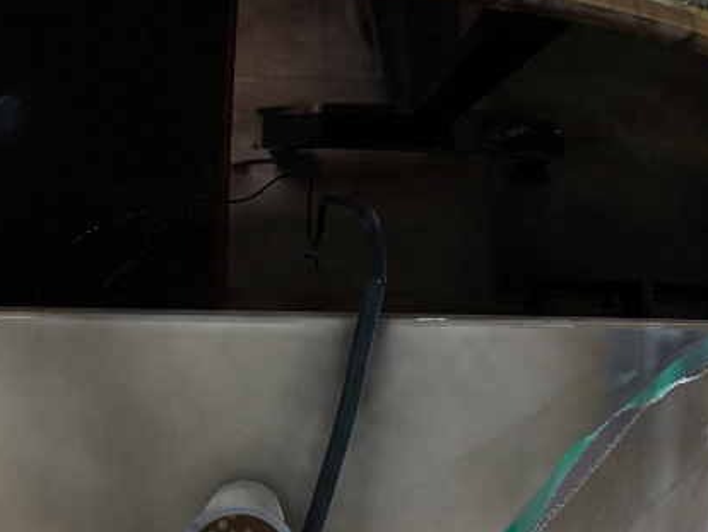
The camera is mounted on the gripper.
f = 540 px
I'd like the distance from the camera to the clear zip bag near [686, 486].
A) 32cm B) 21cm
B) 21cm
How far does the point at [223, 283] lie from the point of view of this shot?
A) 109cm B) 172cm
A) 109cm
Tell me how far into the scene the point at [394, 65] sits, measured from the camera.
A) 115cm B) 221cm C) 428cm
A) 115cm
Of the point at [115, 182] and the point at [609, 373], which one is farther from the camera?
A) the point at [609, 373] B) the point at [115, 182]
B) the point at [115, 182]
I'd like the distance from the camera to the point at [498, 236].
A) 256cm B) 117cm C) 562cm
B) 117cm
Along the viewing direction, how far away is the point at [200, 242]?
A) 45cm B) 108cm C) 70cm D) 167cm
B) 108cm
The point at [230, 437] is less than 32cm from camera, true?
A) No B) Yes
B) Yes
